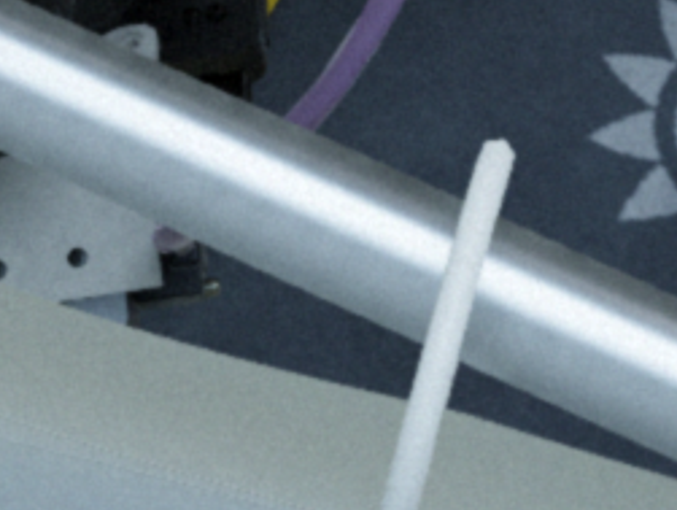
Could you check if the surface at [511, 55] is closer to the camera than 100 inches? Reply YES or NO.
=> YES
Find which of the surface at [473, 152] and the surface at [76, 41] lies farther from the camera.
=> surface at [473, 152]
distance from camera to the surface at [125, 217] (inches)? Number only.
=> 41.3
